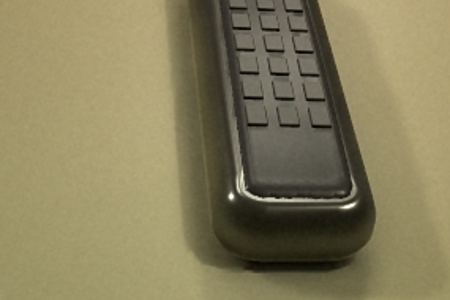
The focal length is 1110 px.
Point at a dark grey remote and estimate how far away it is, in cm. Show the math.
Pixel: (280, 100)
Endpoints: (197, 106), (343, 91)
Apparent size = sqrt((343 - 197)**2 + (106 - 91)**2) = 147 px
True size ~ 4.4 cm
Distance = focal length * true size / apparent size = 1110 * 4.4 / 147 = 33.2 cm
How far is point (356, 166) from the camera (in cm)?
30.6
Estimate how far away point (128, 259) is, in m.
0.291
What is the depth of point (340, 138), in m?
0.312
